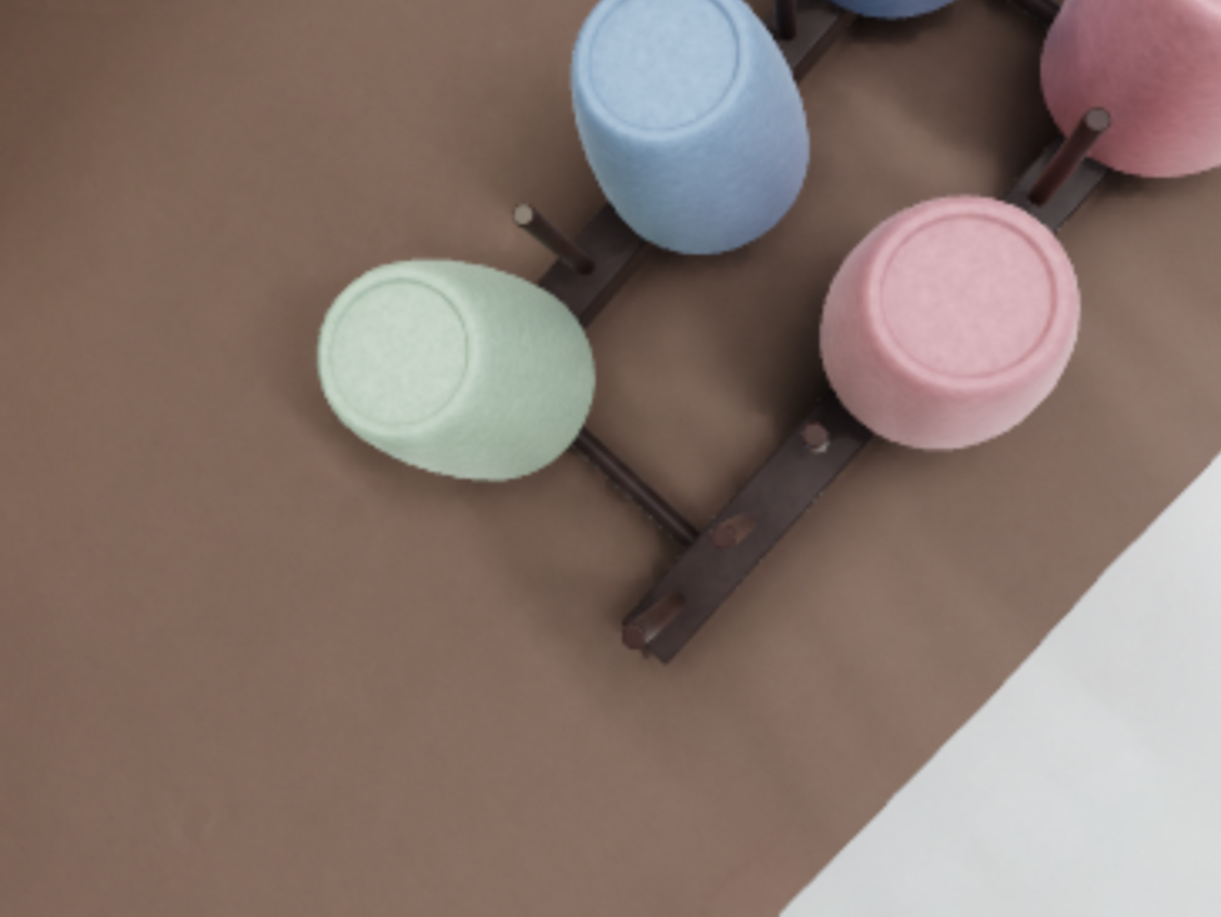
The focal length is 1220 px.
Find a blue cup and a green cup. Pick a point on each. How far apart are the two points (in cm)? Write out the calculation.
Blue cup: at (657, 51), depth ≈ 35.3 cm
Green cup: at (503, 383), depth ≈ 36.6 cm
Difference in the image plane ≈ 10.6 cm
Depth difference = 36.6 - 35.3 = 1.3 cm
Straight-line distance = sqrt(difference in the image plane^2 + depth difference^2) = sqrt(10.6^2 + 1.3^2) = 10.7 cm
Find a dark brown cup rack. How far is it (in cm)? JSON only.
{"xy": [730, 530], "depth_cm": 34.2}
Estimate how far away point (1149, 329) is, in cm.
43.0
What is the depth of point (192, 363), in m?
0.525
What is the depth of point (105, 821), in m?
0.510
